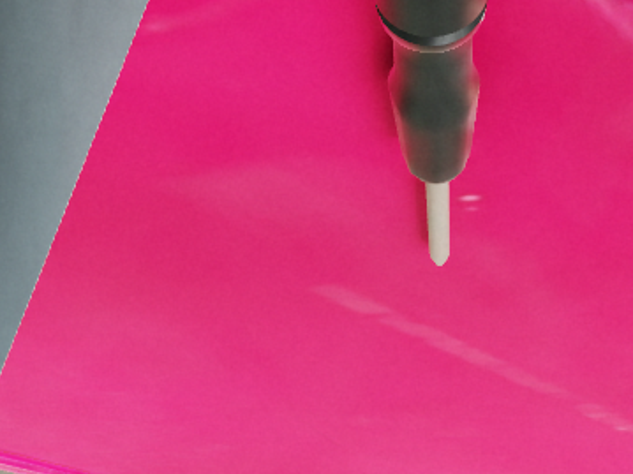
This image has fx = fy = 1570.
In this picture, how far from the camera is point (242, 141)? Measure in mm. 193 mm
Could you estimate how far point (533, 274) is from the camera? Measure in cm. 23.7 cm
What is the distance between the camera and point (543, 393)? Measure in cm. 30.3 cm
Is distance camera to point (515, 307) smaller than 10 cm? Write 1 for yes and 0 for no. 0
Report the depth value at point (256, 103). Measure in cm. 18.3 cm
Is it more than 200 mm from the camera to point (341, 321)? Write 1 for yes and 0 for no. 1
